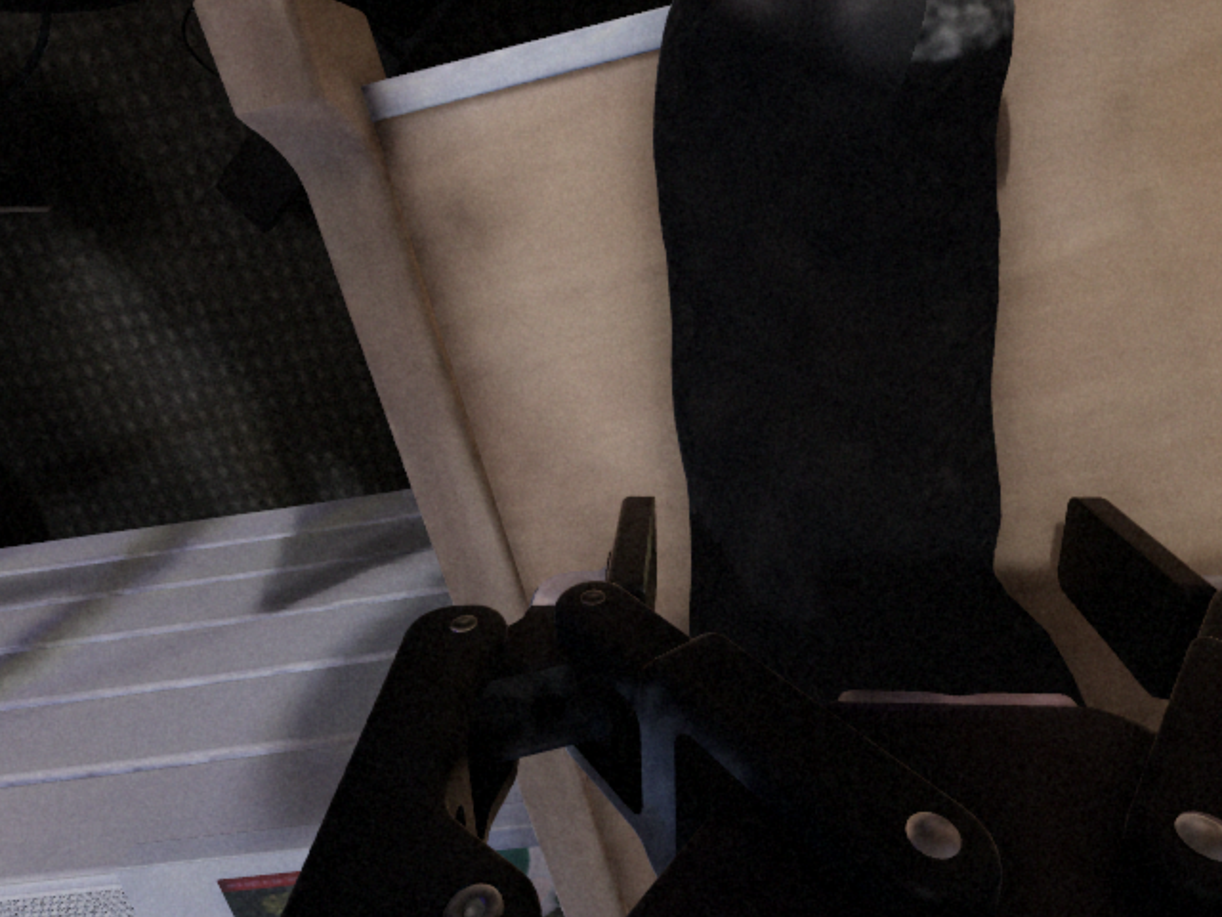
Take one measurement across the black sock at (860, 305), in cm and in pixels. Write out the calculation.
Actual size: about 7.1 cm
Opposite edges: (672, 325), (998, 292)
Size in pixels = sqrt((998 - 672)^2 + (325 - 292)^2) = 328 px
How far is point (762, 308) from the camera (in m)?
0.153
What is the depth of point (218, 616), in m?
0.587
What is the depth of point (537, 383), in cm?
18.0
